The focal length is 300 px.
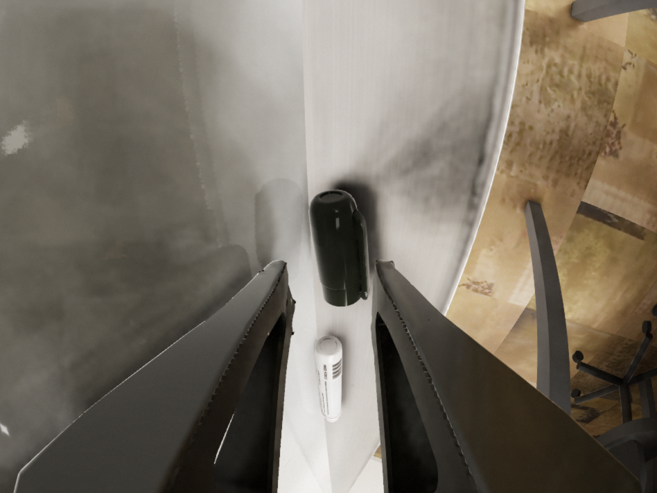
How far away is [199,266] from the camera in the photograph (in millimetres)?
61

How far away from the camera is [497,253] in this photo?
94.1 centimetres

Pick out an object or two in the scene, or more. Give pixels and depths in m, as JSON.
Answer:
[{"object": "black cap", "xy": [339, 273], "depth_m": 0.099}]

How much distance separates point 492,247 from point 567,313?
1.543 ft

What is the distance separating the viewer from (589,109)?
1.757ft

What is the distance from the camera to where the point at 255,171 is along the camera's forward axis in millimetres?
70

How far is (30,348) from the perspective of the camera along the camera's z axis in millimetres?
26

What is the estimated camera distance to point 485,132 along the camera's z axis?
0.216 feet

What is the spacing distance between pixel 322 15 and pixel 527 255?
42.55 inches

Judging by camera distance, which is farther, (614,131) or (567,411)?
(614,131)

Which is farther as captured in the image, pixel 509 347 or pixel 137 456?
pixel 509 347

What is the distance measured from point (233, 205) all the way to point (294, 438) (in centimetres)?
16.8

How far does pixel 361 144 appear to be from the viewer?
8.5 cm

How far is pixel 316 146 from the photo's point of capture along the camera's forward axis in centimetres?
9.2

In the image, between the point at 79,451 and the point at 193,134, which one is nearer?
the point at 79,451

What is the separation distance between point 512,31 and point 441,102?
2.7 centimetres

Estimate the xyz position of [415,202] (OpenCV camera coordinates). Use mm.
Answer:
(27, -14, 88)

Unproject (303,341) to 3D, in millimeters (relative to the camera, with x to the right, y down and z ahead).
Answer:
(-12, 44, 133)
